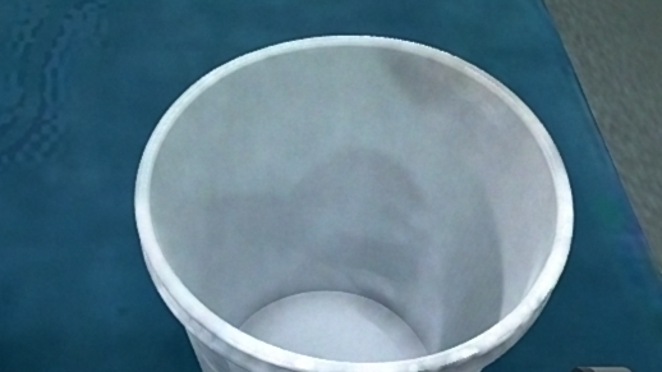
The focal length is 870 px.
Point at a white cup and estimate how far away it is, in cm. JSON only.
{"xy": [359, 221], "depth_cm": 20.6}
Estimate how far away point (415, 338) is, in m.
0.220
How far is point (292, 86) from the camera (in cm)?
17.4
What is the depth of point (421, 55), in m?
0.166
